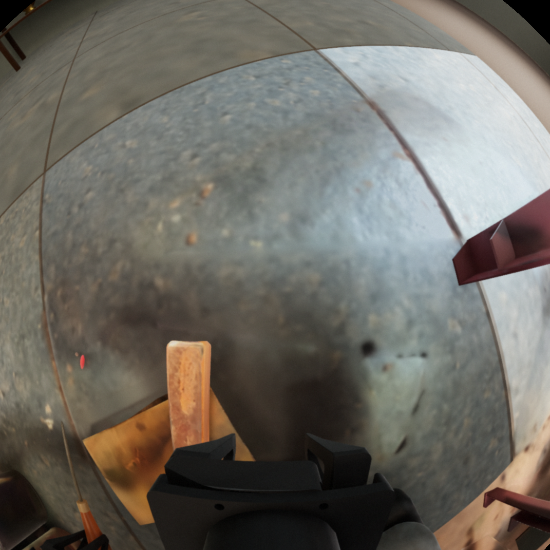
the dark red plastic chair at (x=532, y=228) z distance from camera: 25.8 cm
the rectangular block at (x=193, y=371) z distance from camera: 24.7 cm
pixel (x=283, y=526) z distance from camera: 5.9 cm
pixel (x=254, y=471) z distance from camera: 9.0 cm
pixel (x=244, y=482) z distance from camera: 8.2 cm
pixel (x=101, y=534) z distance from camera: 15.8 cm
